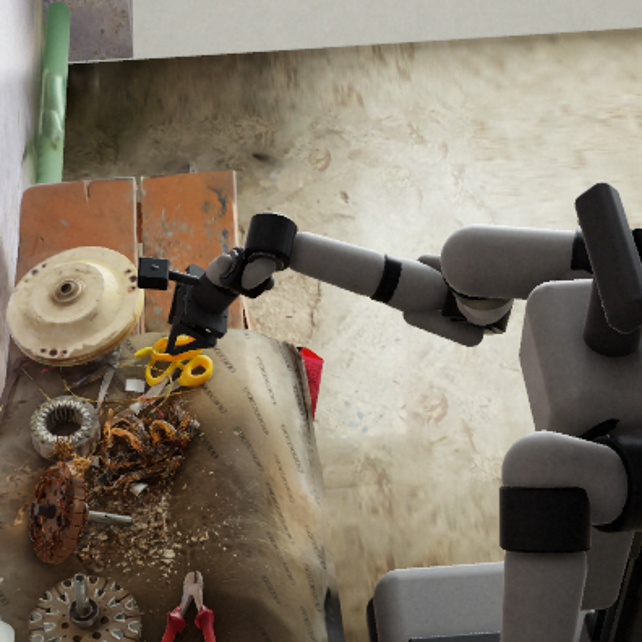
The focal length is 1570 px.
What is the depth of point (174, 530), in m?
2.059
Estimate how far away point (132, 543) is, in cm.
204.7
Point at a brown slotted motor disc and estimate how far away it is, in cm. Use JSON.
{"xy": [80, 602], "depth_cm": 186.9}
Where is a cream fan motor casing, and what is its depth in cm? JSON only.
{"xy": [81, 305], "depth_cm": 222.4}
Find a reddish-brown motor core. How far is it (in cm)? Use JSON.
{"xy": [49, 524], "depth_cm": 200.9}
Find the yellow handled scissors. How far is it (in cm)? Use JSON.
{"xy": [153, 393], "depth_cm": 220.3}
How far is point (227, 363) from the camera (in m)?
2.240
